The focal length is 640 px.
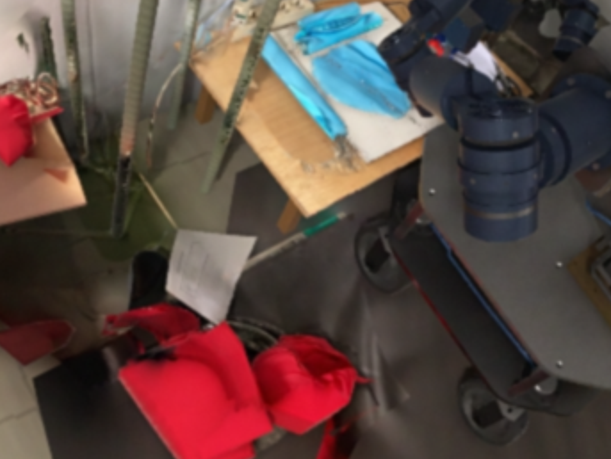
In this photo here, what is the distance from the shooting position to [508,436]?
120.9cm

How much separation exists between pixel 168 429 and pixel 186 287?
30.0 centimetres

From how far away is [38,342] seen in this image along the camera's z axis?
44.31 inches

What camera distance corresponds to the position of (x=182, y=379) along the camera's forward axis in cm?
108.4

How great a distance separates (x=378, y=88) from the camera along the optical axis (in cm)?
139.6

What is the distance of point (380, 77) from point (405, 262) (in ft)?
1.51

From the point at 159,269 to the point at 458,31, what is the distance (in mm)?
746

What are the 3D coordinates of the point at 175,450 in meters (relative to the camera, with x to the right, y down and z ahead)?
(-0.225, 0.398, 1.083)

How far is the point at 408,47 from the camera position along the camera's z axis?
934mm

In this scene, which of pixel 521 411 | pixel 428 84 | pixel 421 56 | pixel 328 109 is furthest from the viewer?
pixel 328 109

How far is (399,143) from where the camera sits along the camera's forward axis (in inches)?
52.85

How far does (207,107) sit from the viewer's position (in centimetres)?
148.8

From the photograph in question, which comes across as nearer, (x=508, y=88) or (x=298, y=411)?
(x=298, y=411)

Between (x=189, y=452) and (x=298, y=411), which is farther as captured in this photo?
(x=298, y=411)

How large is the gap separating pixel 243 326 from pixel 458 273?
43.9cm

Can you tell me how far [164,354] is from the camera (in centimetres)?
111.7

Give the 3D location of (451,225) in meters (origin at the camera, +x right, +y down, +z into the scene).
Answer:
(0.245, -0.005, 1.063)
